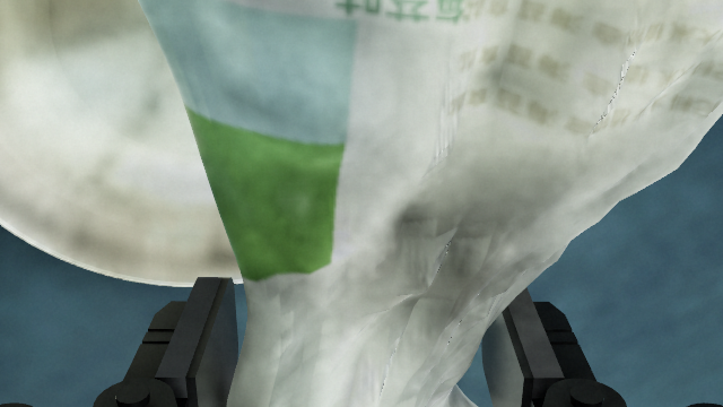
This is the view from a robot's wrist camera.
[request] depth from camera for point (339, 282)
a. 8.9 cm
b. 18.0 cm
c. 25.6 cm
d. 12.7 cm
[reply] d
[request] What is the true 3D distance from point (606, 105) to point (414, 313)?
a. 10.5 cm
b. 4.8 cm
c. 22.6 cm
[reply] b
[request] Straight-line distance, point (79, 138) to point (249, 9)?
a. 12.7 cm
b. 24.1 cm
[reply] a
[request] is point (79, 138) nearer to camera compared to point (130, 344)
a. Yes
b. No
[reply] a
